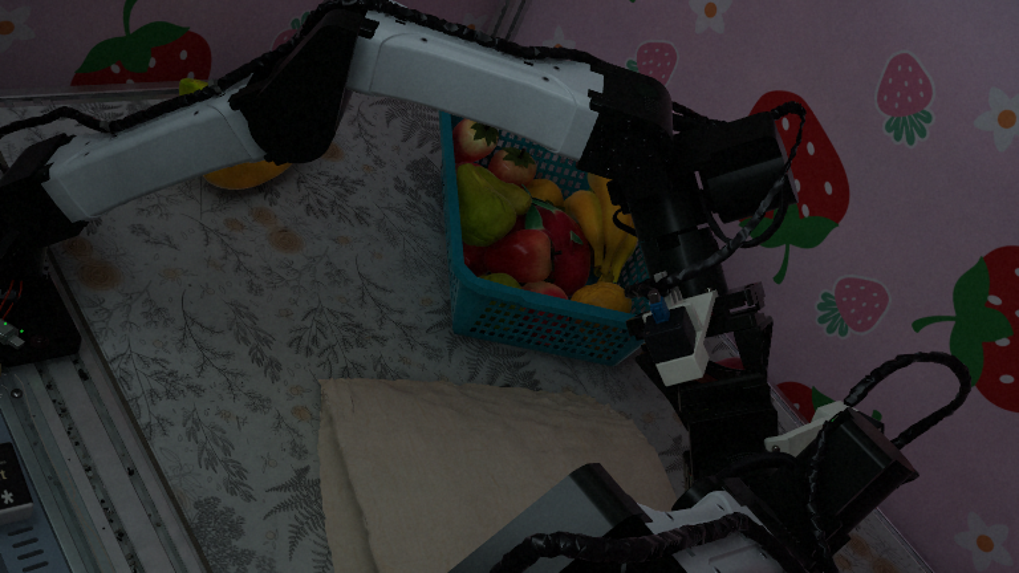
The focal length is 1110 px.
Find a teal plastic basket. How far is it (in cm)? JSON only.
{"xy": [471, 296], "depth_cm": 110.9}
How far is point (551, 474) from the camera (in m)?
1.011
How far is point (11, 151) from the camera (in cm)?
111.5
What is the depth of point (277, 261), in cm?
114.8
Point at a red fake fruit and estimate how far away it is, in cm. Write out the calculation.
Position in the image: (524, 259)
Edges: (484, 255), (554, 255)
Span in the image = 554 - 484 = 70 px
True span ≈ 7.6 cm
Depth = focal length · true span / span in the image = 1110 · 7.6 / 70 = 120.5 cm
